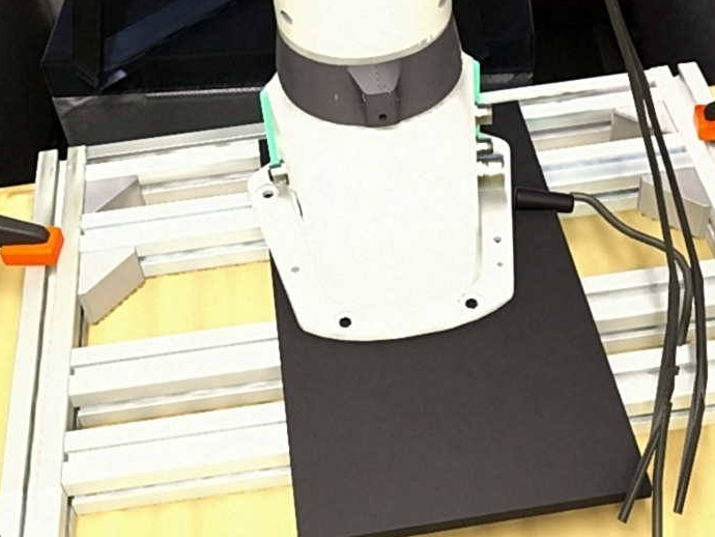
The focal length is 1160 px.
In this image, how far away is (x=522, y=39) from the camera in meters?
1.262

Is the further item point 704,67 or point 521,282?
point 704,67

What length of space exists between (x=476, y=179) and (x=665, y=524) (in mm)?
232

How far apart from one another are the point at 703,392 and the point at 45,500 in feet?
1.229

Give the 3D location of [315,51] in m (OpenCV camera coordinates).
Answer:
(-0.025, -0.129, 0.689)

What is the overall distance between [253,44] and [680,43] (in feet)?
2.552

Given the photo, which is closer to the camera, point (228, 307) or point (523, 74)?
point (228, 307)

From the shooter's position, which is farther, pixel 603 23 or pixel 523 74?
pixel 603 23

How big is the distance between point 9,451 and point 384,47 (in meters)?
0.327

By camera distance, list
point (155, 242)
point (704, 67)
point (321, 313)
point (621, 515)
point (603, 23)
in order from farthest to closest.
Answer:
1. point (603, 23)
2. point (704, 67)
3. point (155, 242)
4. point (321, 313)
5. point (621, 515)

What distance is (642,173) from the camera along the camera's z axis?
811mm

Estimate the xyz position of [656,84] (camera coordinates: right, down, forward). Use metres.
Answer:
(0.226, -0.139, 0.875)

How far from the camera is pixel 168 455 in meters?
0.682

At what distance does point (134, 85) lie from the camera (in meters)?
1.327

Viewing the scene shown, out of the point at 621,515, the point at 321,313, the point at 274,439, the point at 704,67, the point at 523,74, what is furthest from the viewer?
the point at 704,67

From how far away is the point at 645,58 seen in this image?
205.2 cm

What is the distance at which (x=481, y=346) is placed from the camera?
708 mm

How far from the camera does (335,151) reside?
0.704m

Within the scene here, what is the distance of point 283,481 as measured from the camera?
700 millimetres

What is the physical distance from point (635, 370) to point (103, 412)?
331 millimetres

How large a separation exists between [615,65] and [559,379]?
5.123 ft

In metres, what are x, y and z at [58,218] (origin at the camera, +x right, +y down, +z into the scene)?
(-0.218, -0.037, 0.844)

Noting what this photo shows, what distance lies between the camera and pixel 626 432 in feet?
2.156
